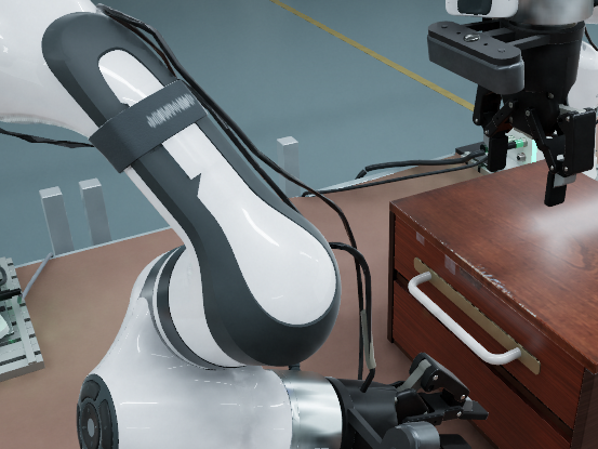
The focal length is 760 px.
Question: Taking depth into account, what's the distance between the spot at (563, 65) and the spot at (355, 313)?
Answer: 50.9 centimetres

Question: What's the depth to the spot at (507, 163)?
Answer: 140.5 centimetres

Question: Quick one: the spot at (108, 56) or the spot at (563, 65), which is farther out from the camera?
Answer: the spot at (563, 65)

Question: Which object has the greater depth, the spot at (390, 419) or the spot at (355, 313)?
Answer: the spot at (355, 313)

